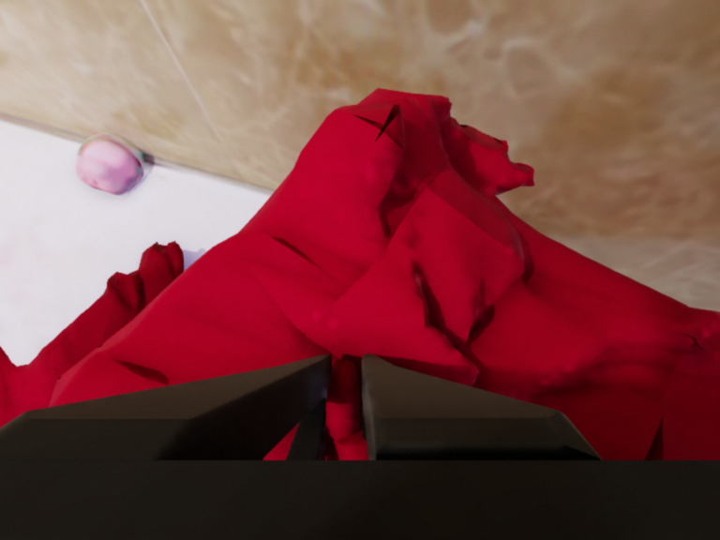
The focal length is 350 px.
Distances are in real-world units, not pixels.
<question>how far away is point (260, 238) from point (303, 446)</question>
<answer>About 6.8 cm, straight-line.</answer>
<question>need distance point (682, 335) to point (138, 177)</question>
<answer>Somewhere around 55.8 cm.</answer>
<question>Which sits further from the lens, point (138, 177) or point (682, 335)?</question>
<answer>Point (138, 177) is more distant.</answer>
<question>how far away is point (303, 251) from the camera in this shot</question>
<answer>Looks like 12.5 cm.</answer>
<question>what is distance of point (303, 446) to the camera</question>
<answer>I'd estimate 8.5 cm.</answer>
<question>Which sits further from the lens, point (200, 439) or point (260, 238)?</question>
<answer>Point (260, 238), I'd say.</answer>
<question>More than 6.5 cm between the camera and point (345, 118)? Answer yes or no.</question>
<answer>Yes.</answer>
